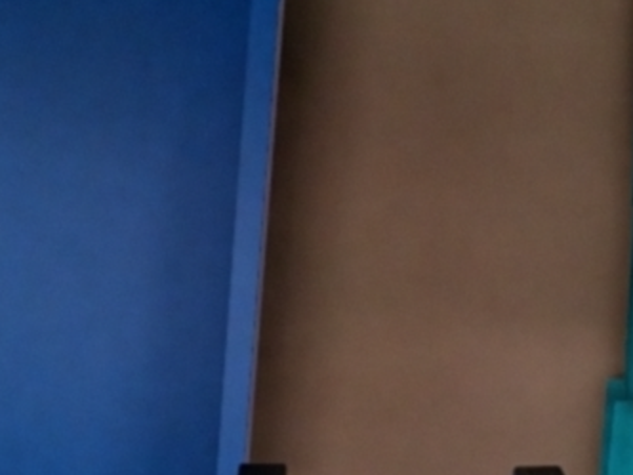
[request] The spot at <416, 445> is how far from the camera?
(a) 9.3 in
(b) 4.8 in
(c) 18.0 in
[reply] c
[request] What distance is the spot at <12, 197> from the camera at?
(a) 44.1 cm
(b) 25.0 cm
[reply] a
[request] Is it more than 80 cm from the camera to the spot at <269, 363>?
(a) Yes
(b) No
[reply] b
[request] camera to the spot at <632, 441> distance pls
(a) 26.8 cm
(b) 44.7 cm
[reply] b
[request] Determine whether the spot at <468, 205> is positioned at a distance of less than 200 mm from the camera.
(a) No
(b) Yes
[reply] a
